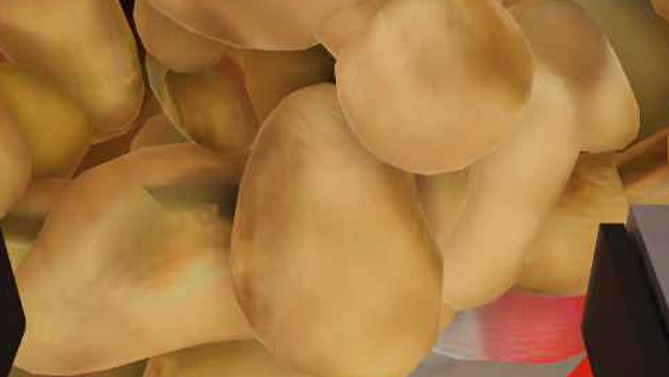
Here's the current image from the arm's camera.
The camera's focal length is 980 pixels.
Input: Is it the surface at (51, 81) or the surface at (615, 23) that's farther from the camera?
Output: Between the surface at (615, 23) and the surface at (51, 81), the one that lies farther from the camera is the surface at (615, 23).
Input: Where along the depth axis is the surface at (238, 353), counting from the camera, in centimeters?
Output: The depth of the surface at (238, 353) is 17.9 centimetres.
Input: camera to the surface at (94, 210) distance pls
Report lengths in centimeters.
Output: The surface at (94, 210) sits 14.8 centimetres from the camera.
Input: Depth estimate for the surface at (69, 139), please. Report lengths in centimeters.
Output: Looking through the camera, the surface at (69, 139) is about 15.7 centimetres away.
Input: please estimate depth for the ginger root near (314, 282)
Report lengths in centimeters.
Output: Relative to the camera, the ginger root near (314, 282) sits at a depth of 13.8 centimetres.
Input: what is distance of the surface at (35, 199) to the camera
Report lengths in centimeters.
Output: Looking through the camera, the surface at (35, 199) is about 15.2 centimetres away.
